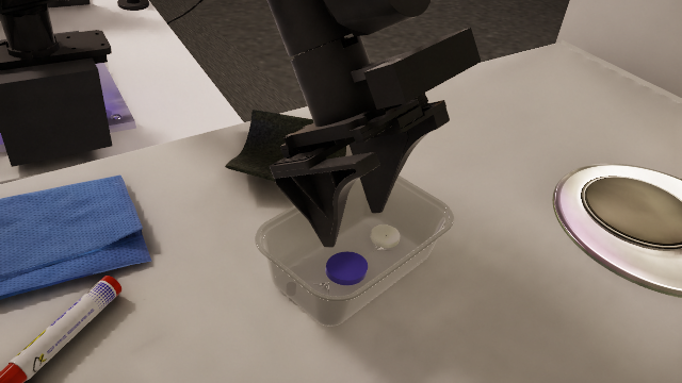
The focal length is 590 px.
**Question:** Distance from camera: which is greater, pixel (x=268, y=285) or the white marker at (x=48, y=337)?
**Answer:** Pixel (x=268, y=285).

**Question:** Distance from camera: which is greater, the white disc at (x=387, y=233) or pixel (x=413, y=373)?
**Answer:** The white disc at (x=387, y=233).

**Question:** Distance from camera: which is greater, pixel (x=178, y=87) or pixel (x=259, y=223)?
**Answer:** Pixel (x=178, y=87).

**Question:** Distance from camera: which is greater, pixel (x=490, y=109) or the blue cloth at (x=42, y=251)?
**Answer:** Pixel (x=490, y=109).

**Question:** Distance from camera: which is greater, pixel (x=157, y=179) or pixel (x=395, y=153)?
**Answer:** Pixel (x=157, y=179).

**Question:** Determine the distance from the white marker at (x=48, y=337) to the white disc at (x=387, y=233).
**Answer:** 12.2 inches.

